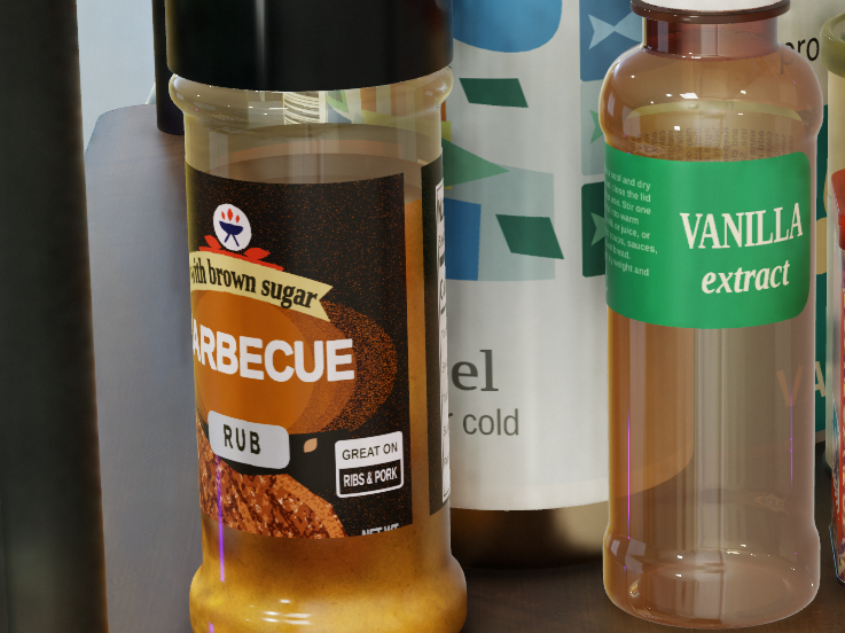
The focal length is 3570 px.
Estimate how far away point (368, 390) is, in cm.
68.0
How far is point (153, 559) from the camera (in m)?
0.757
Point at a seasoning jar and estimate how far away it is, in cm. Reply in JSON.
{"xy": [352, 542], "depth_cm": 68.7}
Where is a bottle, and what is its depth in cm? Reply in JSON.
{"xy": [693, 490], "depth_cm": 70.6}
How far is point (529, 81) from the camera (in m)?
0.715
